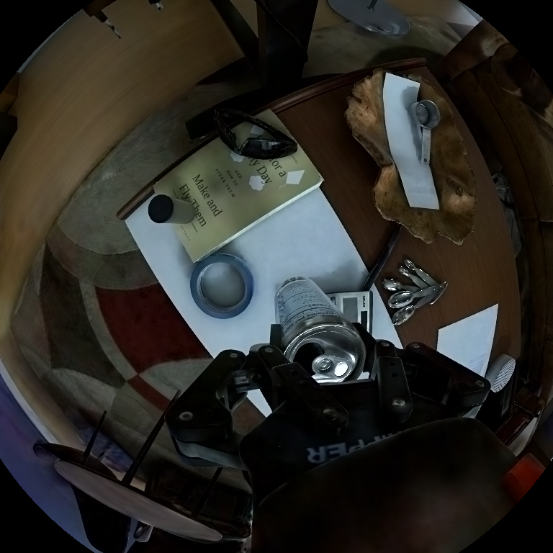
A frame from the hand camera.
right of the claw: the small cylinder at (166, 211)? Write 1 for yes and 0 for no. 0
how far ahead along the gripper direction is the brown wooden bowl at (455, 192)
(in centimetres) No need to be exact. 14 cm from the fingertips.
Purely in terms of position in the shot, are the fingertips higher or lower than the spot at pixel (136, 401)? The fingertips are higher in the shot.
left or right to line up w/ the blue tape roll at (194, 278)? Left.
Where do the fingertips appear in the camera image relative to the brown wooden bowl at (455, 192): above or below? In the camera image, the fingertips are below the brown wooden bowl at (455, 192).
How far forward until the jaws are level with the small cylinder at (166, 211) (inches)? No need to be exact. Approximately 3 in.
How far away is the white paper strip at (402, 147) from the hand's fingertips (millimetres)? I'd put it at 342 mm.
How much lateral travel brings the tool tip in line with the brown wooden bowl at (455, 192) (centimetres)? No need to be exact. Roughly 27 cm right.
